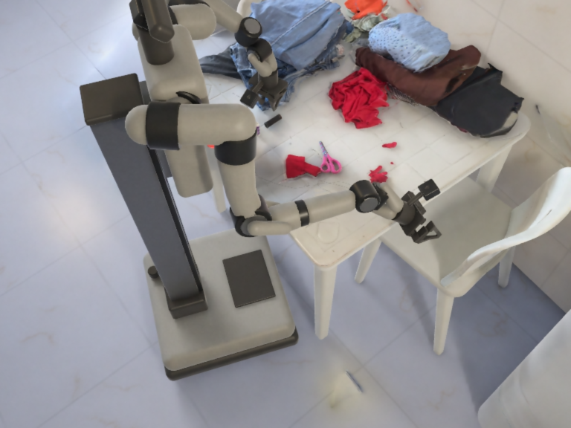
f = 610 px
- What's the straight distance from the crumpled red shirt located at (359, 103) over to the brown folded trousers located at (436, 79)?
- About 0.25 metres.
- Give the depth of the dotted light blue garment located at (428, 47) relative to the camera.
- I'd estimate 1.89 metres.
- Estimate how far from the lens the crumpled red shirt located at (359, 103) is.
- Looks like 1.90 metres.
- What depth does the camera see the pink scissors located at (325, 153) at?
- The pink scissors located at (325, 153) sits about 1.84 metres away.
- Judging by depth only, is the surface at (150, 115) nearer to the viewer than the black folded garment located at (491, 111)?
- yes
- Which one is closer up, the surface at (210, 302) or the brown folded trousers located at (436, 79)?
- The brown folded trousers located at (436, 79) is nearer.
